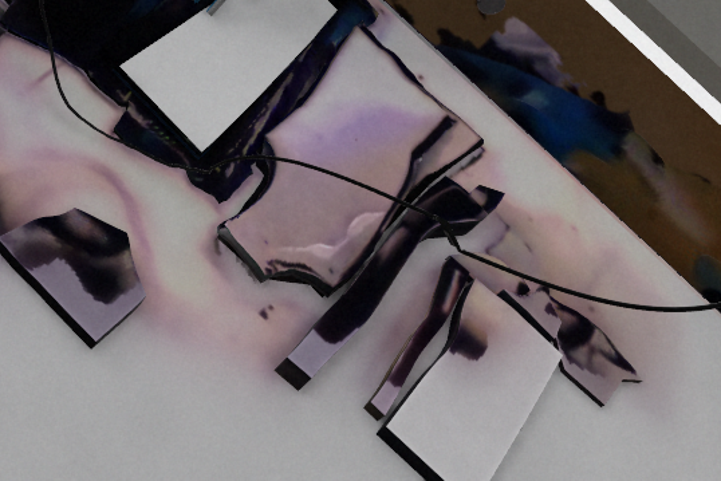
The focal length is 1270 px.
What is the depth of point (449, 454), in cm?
247.5
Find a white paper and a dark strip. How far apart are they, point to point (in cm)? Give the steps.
White paper: at (248, 32), depth ≈ 272.4 cm
Dark strip: at (413, 227), depth ≈ 263.9 cm
Gap in the image plane ≈ 54.4 cm
Depth gap = 272.4 − 263.9 = 8.5 cm
Distance = √(gap in the image plane² + depth gap²) = √(54.4² + 8.5²) = 55.1 cm
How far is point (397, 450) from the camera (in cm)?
248.4
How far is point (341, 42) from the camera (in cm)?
281.5
